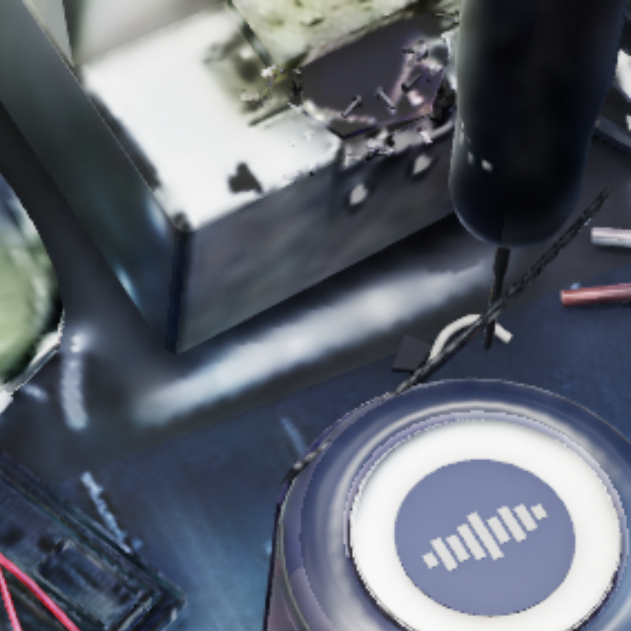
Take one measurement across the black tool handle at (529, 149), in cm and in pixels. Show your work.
Actual size ≈ 3.7 cm
Opposite edges: (453, 138), (588, 158)
Size in pixels = √((588 - 453)² + (158 - 138)²) = 136 px
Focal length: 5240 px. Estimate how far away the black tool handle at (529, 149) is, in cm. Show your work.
Depth = focal length × actual size / size in pixels = 5240 × 3.7 / 136 = 142.6 cm
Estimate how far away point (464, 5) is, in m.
1.37
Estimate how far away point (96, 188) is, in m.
1.60
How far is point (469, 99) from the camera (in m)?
1.39
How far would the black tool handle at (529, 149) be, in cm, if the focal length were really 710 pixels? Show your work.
Depth = focal length × actual size / size in pixels = 710 × 3.7 / 136 = 19.3 cm
